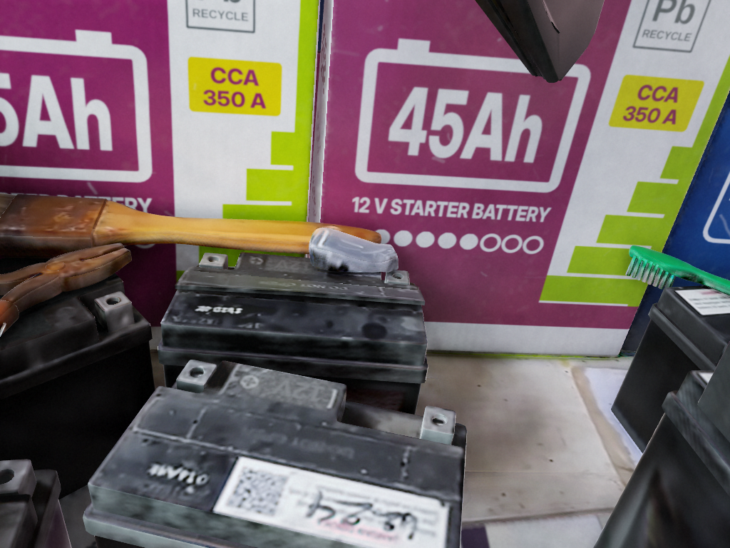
pixel <722, 509>/the translucent plastic container at <338, 249> closer to camera ... Pixel <722, 509>.
the pliers at <43, 286> depth (from camera) ... 23.6 cm.
pixel <115, 173> distance to camera ... 29.3 cm.
closer to camera (pixel <124, 21> vs pixel <562, 26>) ... Pixel <562, 26>.
depth at pixel <321, 180> ... 30.5 cm.
3D distance between pixel <47, 238> and the pliers at <43, 286> ... 3.5 cm.
